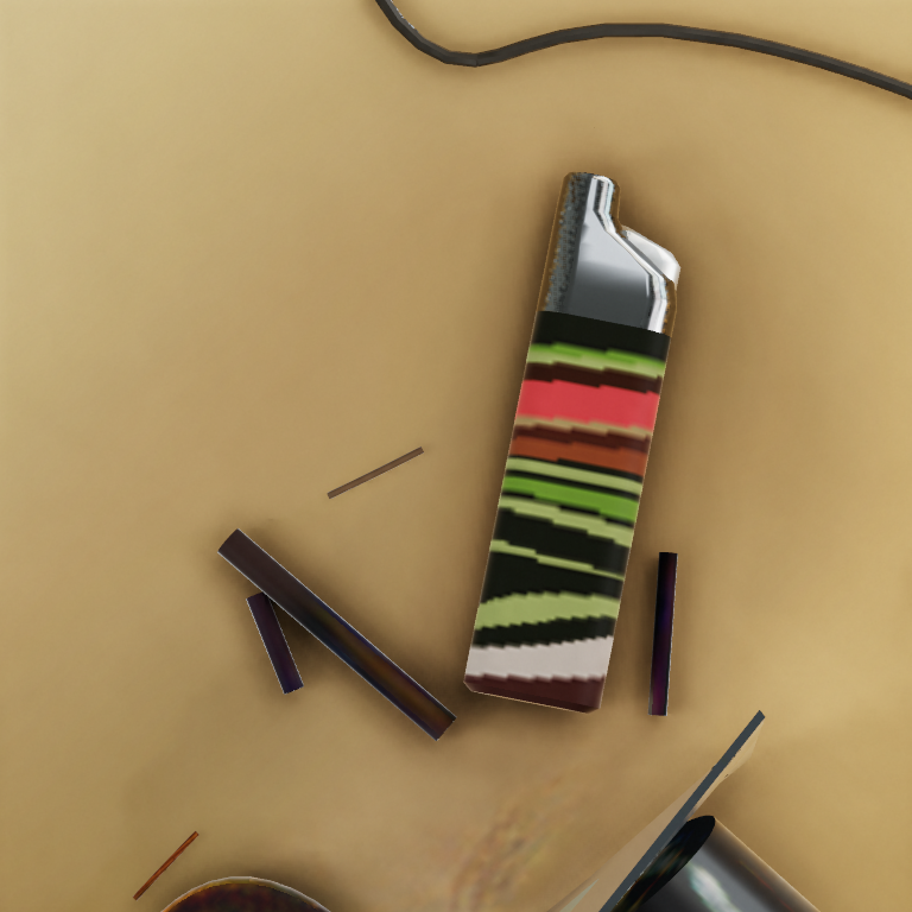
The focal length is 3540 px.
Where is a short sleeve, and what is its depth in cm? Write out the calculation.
Position in the image: (260, 607)
Edge pixels: (255, 593), (294, 690)
Size in pixels = sqrt((294 - 255)^2 + (690 - 593)^2) = 105 px
Physical size ≈ 1.7 cm
Depth = focal length * physical size / size in pixels = 3540 * 1.7 / 105 = 57.3 cm
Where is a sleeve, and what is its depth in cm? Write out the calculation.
Position in the image: (274, 580)
Edge pixels: (226, 539), (446, 729)
Size in pixels = sqrt((446 - 226)^2 + (729 - 539)^2) = 291 px
Physical size ≈ 4.8 cm
Depth = focal length * physical size / size in pixels = 3540 * 4.8 / 291 = 58.4 cm
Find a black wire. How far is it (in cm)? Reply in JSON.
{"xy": [494, 56], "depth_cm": 60.0}
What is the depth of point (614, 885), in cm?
53.0
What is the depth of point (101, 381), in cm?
59.9
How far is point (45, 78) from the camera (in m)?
0.603
